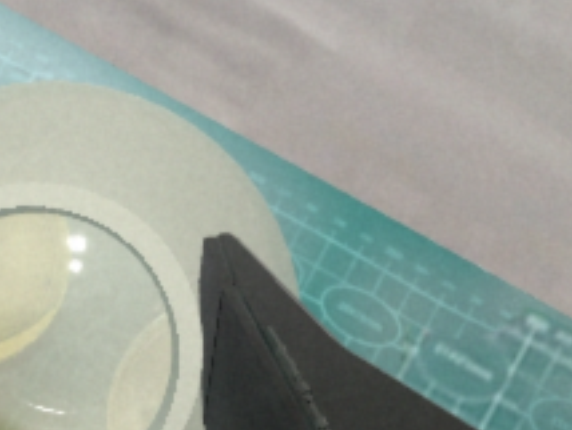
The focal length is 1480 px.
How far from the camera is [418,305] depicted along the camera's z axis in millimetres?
486

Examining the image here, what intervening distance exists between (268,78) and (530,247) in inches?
5.85

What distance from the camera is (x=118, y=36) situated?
71.1 centimetres

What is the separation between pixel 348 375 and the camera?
10.4 cm

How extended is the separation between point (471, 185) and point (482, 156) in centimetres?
1.5

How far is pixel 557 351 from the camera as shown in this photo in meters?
0.491

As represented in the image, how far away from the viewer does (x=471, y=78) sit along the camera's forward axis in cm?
72.8

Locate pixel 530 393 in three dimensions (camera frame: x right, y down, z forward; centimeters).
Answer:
(7.7, 5.7, 48.8)

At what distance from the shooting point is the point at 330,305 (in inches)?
18.94

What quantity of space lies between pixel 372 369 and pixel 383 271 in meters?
0.381

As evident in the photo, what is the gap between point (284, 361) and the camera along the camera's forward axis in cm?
10.6

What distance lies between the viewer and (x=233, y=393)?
124mm

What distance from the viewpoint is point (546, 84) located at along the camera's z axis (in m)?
0.731

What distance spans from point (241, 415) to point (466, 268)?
374 millimetres

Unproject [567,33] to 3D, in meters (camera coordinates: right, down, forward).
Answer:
(0.137, -0.089, 0.733)

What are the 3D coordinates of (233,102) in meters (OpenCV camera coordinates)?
(-0.025, -0.054, 0.716)
